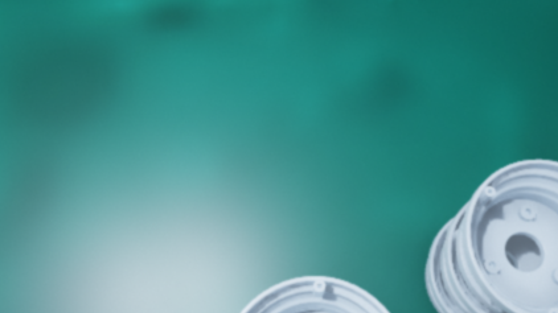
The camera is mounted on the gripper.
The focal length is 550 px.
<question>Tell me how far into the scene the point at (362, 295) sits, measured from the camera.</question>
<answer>17.4 cm.</answer>
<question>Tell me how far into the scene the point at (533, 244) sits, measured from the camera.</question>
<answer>23.9 cm.</answer>
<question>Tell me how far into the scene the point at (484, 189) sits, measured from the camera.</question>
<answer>19.1 cm.</answer>
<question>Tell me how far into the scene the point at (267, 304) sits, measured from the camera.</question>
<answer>18.0 cm.</answer>
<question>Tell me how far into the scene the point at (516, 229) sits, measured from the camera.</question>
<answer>21.1 cm.</answer>
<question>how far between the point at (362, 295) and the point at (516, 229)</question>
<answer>7.8 cm.</answer>
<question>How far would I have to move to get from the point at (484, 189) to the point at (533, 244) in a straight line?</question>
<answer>6.8 cm.</answer>
